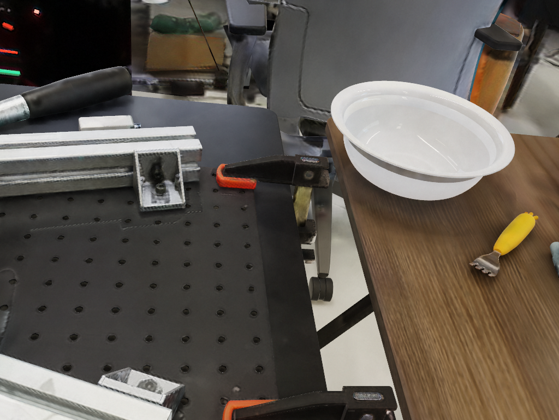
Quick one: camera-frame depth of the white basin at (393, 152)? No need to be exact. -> 76cm
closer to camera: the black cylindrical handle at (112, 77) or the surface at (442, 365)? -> the surface at (442, 365)
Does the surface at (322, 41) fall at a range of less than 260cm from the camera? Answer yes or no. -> yes
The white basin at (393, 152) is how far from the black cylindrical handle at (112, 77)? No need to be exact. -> 35cm
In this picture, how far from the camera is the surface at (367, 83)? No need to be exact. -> 75cm
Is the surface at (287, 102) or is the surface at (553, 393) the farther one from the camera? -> the surface at (287, 102)
